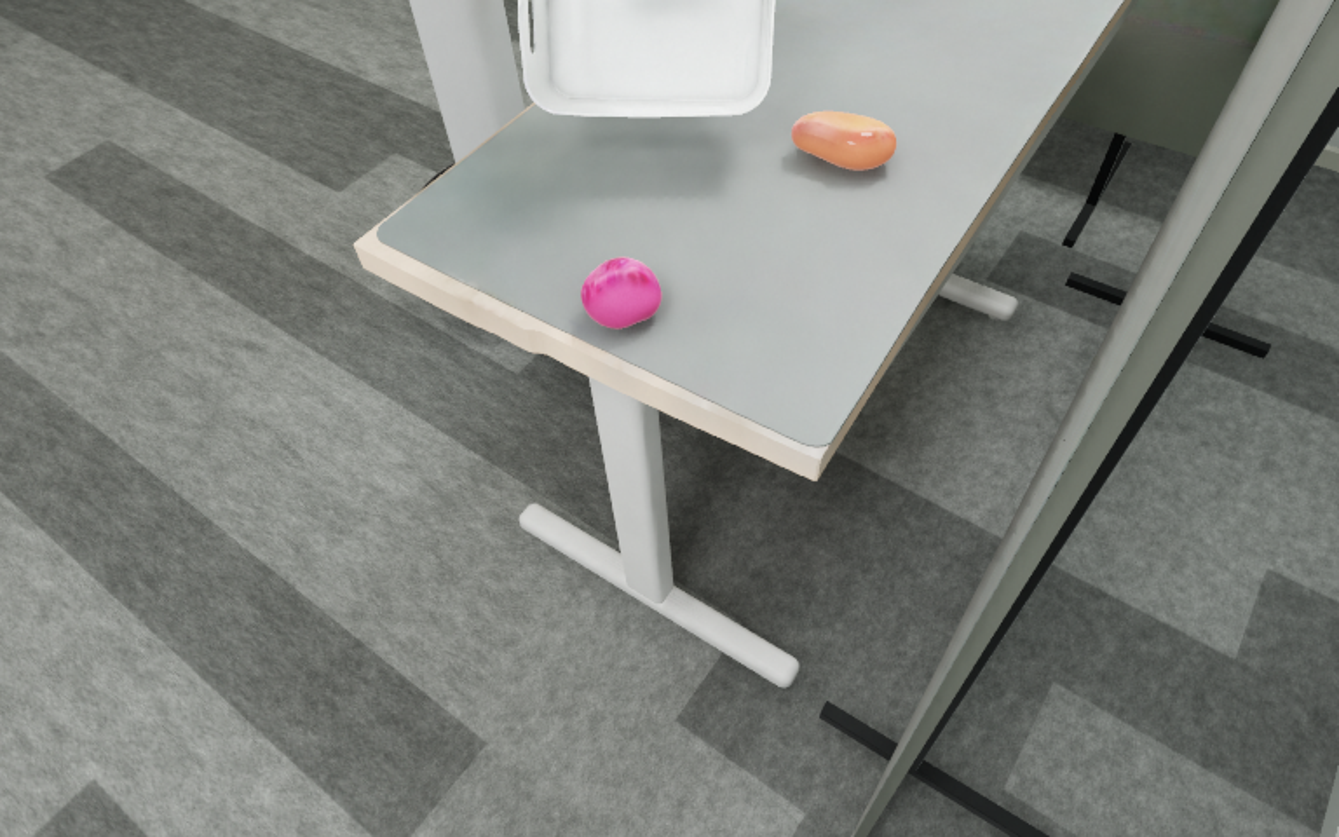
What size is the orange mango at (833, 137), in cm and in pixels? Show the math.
True span ≈ 12.5 cm
Edges: (791, 129), (894, 150)
Span in the image = √((894 − 791)² + (150 − 129)²) = 105 px
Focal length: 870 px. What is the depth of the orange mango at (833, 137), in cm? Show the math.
Depth = focal length × true span ÷ span in the image = 870 × 12.5 ÷ 105 = 103.6 cm
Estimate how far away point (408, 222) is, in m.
1.04
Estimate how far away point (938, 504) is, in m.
1.68
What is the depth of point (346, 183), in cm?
236.9
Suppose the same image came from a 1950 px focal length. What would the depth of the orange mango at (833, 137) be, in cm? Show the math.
Depth = focal length × true span ÷ span in the image = 1950 × 12.5 ÷ 105 = 232.1 cm
